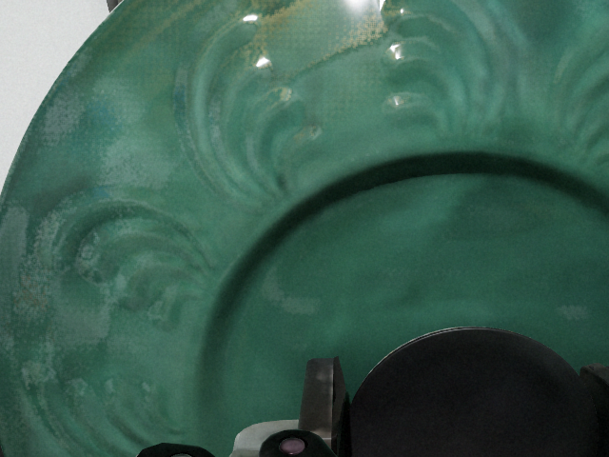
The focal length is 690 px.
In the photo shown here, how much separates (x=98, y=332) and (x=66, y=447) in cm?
3.6

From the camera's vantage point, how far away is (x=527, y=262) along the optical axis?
15.8 centimetres

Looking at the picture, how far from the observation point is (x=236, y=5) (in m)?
0.152

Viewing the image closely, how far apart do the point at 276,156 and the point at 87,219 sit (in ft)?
0.159

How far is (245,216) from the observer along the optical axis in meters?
0.152

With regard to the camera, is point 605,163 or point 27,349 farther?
point 27,349

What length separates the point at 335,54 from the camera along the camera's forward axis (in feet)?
0.483

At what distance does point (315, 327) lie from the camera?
0.539 ft

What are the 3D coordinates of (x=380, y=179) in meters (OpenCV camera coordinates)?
(0.017, -0.011, 0.153)

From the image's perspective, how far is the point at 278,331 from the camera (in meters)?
0.165

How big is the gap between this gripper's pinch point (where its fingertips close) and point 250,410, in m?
0.050

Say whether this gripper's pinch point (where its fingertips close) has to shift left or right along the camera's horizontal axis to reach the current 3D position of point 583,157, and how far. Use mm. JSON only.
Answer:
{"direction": "right", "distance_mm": 23}

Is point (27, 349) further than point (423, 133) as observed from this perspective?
Yes

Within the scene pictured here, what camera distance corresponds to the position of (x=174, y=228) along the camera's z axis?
0.156m

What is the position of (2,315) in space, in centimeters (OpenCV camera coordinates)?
(-7.7, 2.2, 17.7)

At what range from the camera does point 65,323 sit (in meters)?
0.169

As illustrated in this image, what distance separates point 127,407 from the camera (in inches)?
6.57

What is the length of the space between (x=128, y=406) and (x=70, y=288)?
0.032 m

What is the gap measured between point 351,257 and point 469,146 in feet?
0.121

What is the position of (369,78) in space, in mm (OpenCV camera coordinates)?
(14, -32, 146)

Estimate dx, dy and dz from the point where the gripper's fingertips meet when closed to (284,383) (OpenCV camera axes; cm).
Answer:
(-4.1, -0.1, 0.3)

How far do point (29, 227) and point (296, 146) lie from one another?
2.81 inches

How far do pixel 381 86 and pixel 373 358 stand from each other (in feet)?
0.210
